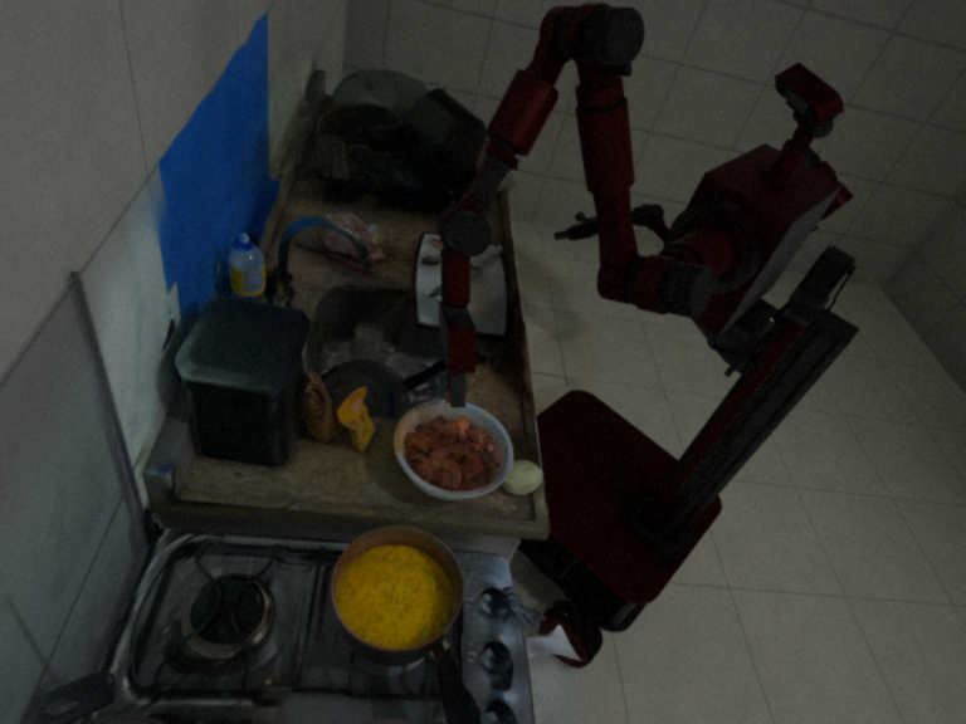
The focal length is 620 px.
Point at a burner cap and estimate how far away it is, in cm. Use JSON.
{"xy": [228, 586], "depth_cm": 87.0}
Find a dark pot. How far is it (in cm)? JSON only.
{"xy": [430, 123], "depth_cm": 154.2}
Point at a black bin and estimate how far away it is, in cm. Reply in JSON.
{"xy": [240, 372], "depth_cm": 88.2}
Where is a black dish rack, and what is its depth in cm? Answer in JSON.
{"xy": [351, 190], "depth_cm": 160.5}
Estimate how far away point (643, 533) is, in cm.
174.5
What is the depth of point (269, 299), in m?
1.280
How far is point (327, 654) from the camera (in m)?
0.860
